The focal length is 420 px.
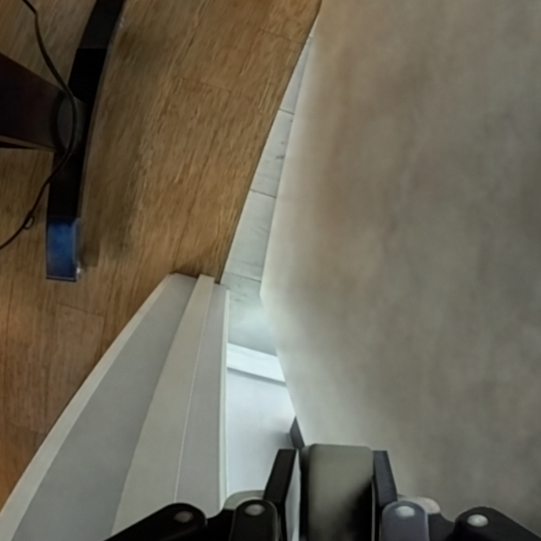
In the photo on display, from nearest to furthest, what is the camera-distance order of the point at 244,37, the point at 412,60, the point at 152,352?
the point at 412,60, the point at 152,352, the point at 244,37

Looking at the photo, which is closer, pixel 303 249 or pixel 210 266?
pixel 303 249

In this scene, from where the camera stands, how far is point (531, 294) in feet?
0.389

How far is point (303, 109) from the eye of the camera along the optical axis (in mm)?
777

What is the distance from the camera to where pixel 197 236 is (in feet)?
3.234

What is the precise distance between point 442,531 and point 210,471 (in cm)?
25.6

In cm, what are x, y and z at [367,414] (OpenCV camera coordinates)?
(5.8, 8.7, 24.1)

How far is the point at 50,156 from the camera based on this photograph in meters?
0.916

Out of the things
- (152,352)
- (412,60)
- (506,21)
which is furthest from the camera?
(152,352)

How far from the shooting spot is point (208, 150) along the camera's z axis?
0.952m

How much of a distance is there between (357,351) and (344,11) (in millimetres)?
528

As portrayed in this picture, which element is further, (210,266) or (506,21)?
(210,266)

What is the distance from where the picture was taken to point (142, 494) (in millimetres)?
244

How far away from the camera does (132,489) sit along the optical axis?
0.245 metres

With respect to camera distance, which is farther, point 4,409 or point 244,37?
point 4,409

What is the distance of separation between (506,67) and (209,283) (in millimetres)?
830

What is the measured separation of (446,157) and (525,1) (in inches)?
3.44

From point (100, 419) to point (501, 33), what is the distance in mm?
388

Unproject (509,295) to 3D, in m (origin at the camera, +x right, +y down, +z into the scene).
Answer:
(0.082, 0.008, 0.130)

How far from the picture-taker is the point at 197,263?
39.26 inches

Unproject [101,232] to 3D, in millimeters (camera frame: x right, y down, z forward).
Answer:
(-404, -95, 962)

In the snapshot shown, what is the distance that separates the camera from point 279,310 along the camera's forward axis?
2.121 ft

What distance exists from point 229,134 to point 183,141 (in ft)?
0.354
